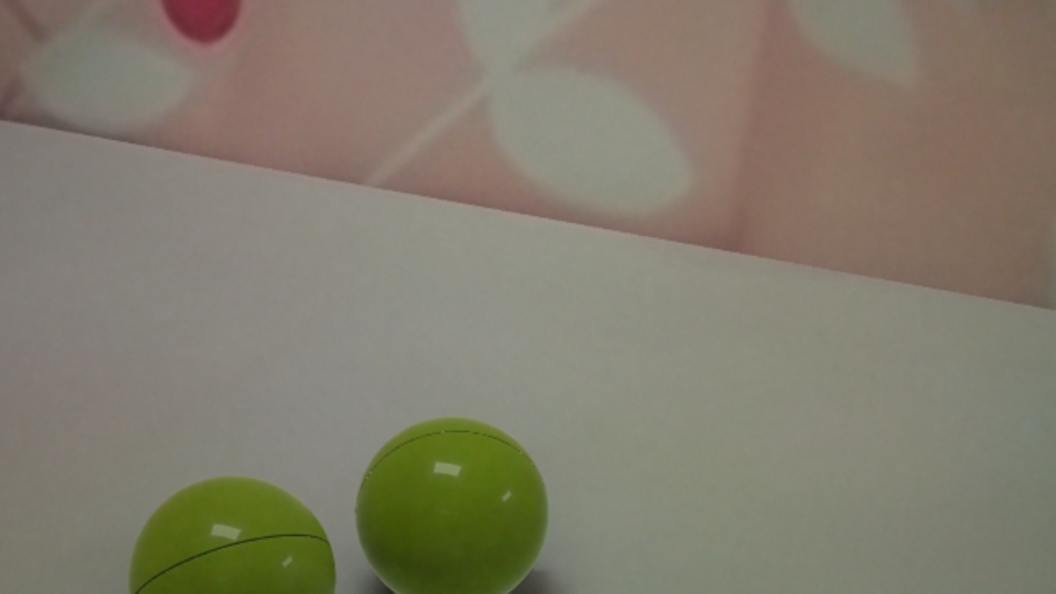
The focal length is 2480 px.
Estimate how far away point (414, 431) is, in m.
0.439
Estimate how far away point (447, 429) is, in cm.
43.6
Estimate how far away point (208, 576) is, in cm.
40.0
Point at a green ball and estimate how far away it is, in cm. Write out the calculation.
Position in the image: (471, 497)
Edges: (356, 504), (549, 504)
Span in the image = 549 - 356 = 193 px
True span ≈ 3.4 cm
Depth = focal length × true span / span in the image = 2480 × 3.4 / 193 = 43.7 cm
